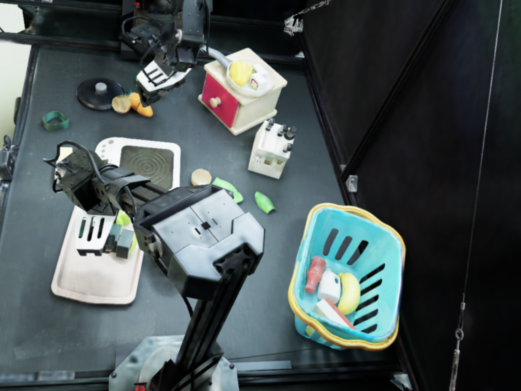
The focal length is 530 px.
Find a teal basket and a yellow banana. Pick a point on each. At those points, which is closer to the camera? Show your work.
Teal basket: pixel (324, 332), depth ~ 85.0 cm
Yellow banana: pixel (348, 307), depth ~ 100.0 cm
Compare the depths: 85.0 < 100.0
Closer: teal basket
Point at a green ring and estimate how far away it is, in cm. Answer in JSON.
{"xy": [60, 127], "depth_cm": 117.4}
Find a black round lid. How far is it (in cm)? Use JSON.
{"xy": [96, 95], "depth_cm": 125.5}
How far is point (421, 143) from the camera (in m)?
0.96
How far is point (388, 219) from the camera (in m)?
1.06
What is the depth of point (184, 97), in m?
1.33
